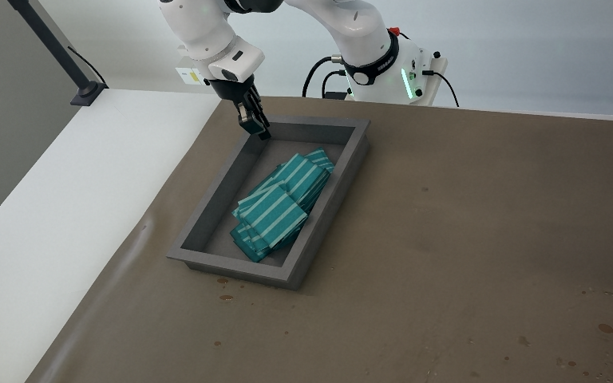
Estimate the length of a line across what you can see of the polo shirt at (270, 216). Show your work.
True size ≈ 24.3 cm
Edge pixels: (238, 247), (330, 161)
Size in pixels = √((330 - 238)² + (247 - 161)²) = 126 px
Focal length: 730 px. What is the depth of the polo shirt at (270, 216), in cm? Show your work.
Depth = focal length × true size / size in pixels = 730 × 24.3 / 126 = 140.8 cm
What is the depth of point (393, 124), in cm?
144.5
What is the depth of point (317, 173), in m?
1.310
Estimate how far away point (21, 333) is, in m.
1.462
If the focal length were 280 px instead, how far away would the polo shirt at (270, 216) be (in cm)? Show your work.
Depth = focal length × true size / size in pixels = 280 × 24.3 / 126 = 54.0 cm
